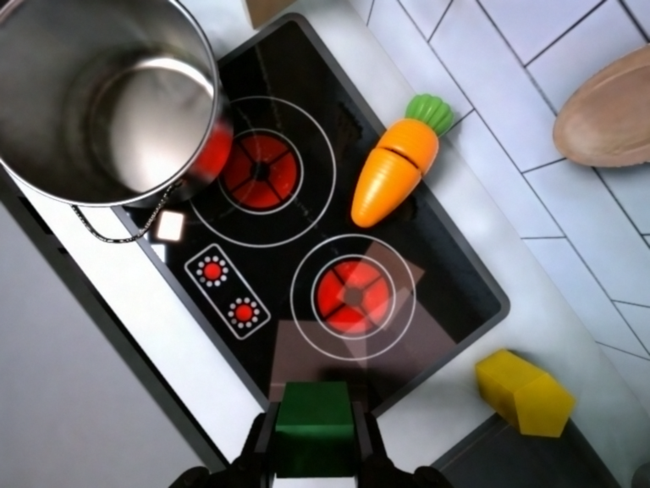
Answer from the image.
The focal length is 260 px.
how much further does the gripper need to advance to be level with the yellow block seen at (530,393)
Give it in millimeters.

around 15 mm

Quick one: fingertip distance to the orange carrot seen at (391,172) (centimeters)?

around 14.9 cm

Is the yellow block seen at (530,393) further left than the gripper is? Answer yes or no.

no

